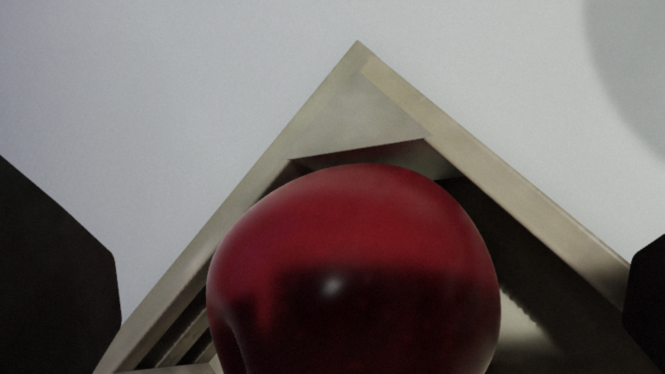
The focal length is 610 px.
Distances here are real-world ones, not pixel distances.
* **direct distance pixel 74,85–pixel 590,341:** 26.0 centimetres
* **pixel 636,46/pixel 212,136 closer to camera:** Pixel 636,46
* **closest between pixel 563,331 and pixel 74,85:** Pixel 563,331
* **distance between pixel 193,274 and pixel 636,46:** 15.4 centimetres
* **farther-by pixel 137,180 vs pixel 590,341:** 9.7 centimetres
